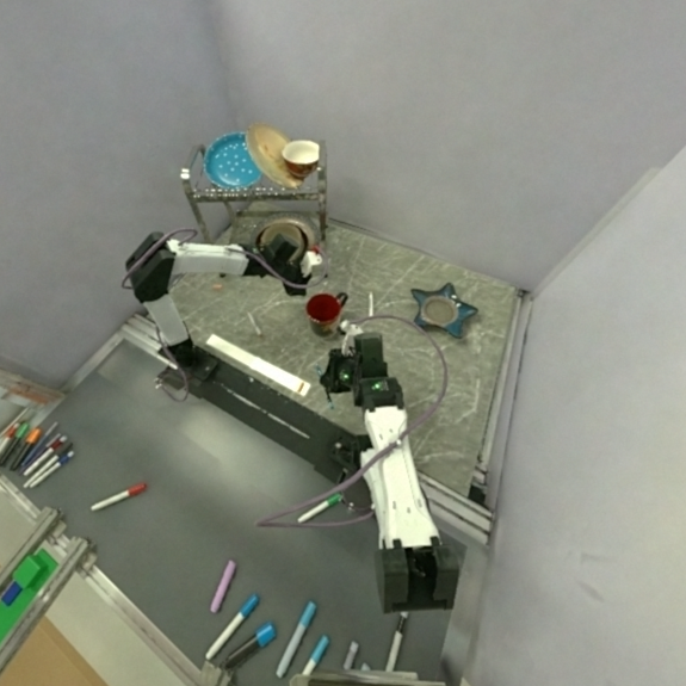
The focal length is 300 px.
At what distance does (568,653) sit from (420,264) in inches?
37.38

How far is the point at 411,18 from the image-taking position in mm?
588

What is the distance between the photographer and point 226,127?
0.958 metres

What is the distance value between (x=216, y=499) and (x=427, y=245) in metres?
1.054

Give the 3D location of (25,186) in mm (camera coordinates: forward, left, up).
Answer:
(540, 710, 355)

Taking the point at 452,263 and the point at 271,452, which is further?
the point at 452,263

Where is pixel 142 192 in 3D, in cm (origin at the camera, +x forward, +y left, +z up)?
(79.0, 62.0, 47.4)

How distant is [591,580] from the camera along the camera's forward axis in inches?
21.07

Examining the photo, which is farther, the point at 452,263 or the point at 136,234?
the point at 452,263

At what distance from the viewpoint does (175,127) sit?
30.85 inches

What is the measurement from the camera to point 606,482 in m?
0.564

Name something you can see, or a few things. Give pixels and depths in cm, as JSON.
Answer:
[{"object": "mug", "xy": [327, 308], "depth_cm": 97.7}, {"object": "metal dish rack", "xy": [190, 196], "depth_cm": 73.5}, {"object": "blue star shaped dish", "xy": [432, 303], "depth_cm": 105.2}, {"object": "bowl", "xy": [298, 156], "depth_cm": 82.9}]

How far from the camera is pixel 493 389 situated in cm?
94.7

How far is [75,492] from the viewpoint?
0.769 meters

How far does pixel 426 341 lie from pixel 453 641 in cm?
65.5

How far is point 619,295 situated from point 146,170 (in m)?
1.236

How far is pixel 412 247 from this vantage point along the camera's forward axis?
3.869ft

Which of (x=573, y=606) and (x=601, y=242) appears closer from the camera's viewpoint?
(x=573, y=606)
